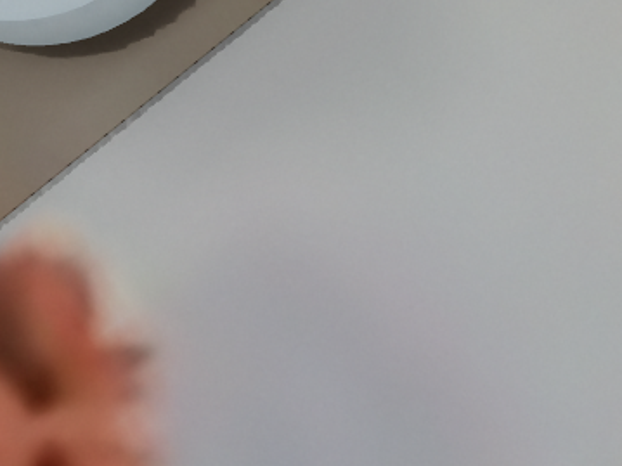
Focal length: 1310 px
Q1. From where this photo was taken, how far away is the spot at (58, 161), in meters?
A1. I'd say 0.202m.

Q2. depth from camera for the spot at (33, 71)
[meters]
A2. Its depth is about 0.203m.

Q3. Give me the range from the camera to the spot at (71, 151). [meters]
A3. That's 0.202m.

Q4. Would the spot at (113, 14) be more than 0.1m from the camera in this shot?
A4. Yep.

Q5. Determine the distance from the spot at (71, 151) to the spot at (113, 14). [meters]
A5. 0.022m

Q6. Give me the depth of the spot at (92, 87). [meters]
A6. That's 0.202m.

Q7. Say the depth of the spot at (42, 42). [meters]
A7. 0.201m, roughly.

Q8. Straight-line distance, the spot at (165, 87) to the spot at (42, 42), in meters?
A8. roughly 0.020m

